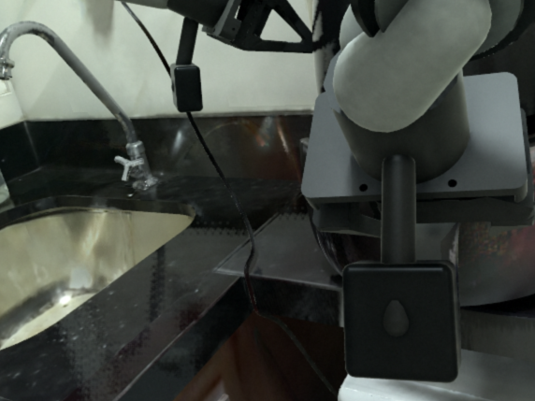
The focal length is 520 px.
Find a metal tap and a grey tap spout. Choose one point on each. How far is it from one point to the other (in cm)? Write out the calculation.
Metal tap: at (141, 173), depth ≈ 81.9 cm
Grey tap spout: at (24, 27), depth ≈ 66.1 cm
Gap in the image plane ≈ 21.1 cm
Depth gap = 81.9 − 66.1 = 15.8 cm
Straight-line distance = √(gap in the image plane² + depth gap²) = √(21.1² + 15.8²) = 26.4 cm
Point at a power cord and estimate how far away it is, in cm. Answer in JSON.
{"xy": [249, 260], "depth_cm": 50.2}
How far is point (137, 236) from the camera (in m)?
0.82
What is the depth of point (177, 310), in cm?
45.9
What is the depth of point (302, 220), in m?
0.59
